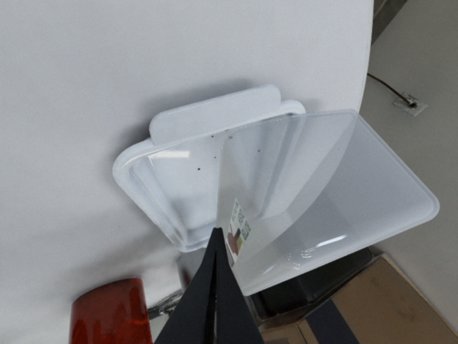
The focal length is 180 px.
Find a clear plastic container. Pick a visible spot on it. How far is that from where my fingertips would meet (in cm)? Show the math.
Where the fingertips would meet: pixel (218, 233), depth ≈ 12.8 cm
Clear plastic container: pixel (337, 186), depth ≈ 7.3 cm
Ahead = object depth − fingertip depth = 7.3 − 12.8 = -5.5 cm
Right of the fingertips ≈ 5.0 cm
Down from the fingertips ≈ -3.7 cm
Distance = √(ahead² + right² + down²) = √((-5.5)² + 5.0² + (-3.7)²) = 8.3 cm
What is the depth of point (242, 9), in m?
0.069
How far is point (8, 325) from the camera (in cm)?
20.0
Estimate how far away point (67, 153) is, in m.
0.083
